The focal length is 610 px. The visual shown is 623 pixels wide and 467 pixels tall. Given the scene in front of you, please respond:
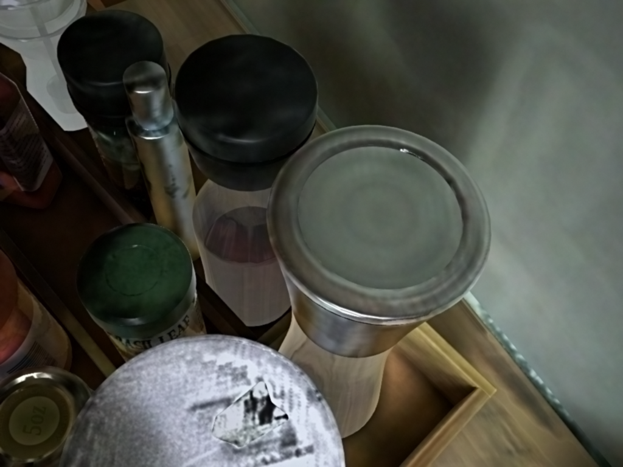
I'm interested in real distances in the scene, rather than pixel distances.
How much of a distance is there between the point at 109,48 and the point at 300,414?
7.02 inches

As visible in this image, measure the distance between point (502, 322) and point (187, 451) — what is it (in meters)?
0.24

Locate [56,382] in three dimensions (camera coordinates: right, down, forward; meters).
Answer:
(-0.106, 0.062, 0.255)

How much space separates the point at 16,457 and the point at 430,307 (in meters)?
0.18

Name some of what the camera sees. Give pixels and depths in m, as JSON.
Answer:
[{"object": "herb jar", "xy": [139, 298], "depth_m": 0.246}]

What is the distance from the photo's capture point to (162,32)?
468 millimetres

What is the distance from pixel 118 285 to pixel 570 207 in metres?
0.20

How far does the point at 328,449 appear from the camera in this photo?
0.19 meters

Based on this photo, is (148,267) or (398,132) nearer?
(398,132)

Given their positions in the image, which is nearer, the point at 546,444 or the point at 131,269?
the point at 131,269

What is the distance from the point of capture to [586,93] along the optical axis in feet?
0.77

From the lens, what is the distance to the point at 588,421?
341 millimetres

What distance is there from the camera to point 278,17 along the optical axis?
439 millimetres

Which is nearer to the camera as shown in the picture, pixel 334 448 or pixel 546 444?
pixel 334 448

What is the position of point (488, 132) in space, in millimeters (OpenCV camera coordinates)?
(86, -49, 297)

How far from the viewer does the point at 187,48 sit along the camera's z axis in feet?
1.52

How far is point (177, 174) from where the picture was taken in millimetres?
287

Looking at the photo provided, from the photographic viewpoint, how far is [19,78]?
0.41 metres
